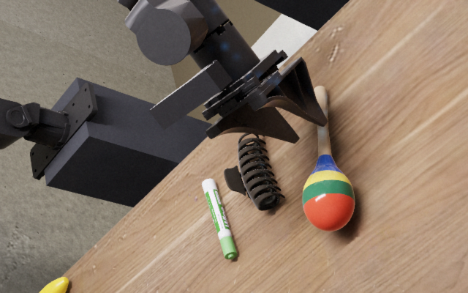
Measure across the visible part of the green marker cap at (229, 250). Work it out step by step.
Actual size ≈ 3.0 cm
Edge pixels: (224, 236), (232, 259)
Size in the image = √((232 − 224)² + (259 − 236)²) = 24 px
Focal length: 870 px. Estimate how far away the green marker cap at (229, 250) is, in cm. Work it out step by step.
Depth = focal length × actual size / size in the image = 870 × 3.0 / 24 = 108.8 cm
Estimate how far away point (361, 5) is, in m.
1.031
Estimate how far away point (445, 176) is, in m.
0.877
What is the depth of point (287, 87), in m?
0.935
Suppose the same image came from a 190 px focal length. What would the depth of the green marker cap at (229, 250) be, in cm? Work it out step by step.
Depth = focal length × actual size / size in the image = 190 × 3.0 / 24 = 23.8 cm
